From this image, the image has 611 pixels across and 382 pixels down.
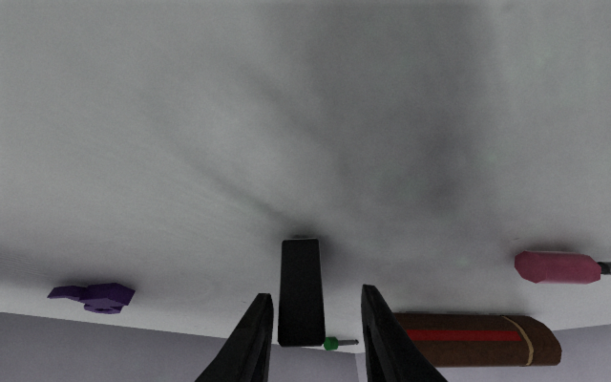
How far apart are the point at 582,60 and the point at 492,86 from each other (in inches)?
0.74

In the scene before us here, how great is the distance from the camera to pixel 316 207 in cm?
8.8

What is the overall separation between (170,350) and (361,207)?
1.226 feet

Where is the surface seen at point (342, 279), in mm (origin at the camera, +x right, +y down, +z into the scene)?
(26, 63, 148)

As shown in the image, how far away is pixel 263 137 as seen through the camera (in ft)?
0.206

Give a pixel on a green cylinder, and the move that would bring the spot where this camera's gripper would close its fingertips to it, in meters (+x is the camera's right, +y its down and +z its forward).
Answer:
[333, 343], offset (0.039, 0.173, 0.211)

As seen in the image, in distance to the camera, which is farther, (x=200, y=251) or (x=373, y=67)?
(x=200, y=251)

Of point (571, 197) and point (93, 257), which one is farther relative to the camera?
point (93, 257)

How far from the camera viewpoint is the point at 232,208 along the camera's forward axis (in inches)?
3.44

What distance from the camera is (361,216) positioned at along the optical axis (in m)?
0.093

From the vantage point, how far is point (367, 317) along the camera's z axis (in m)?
0.082

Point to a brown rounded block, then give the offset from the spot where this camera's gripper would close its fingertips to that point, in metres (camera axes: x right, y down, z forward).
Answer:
(544, 354), offset (0.232, 0.110, 0.109)

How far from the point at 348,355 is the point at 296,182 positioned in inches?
24.47

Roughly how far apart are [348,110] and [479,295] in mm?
220

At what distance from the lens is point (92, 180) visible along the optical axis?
0.074m

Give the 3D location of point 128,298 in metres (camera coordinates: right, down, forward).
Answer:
(-0.127, 0.077, 0.149)

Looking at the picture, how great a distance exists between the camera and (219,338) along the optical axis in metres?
0.346

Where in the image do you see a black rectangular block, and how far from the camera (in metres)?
(300,281), 0.088 metres

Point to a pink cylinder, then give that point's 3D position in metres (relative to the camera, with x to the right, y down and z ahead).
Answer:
[543,272], at (0.126, 0.043, 0.110)

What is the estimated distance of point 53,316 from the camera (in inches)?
8.11

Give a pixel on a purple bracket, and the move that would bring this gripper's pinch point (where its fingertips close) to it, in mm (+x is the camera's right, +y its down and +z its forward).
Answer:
(115, 299), offset (-131, 23, 46)

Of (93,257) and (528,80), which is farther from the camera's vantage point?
(93,257)
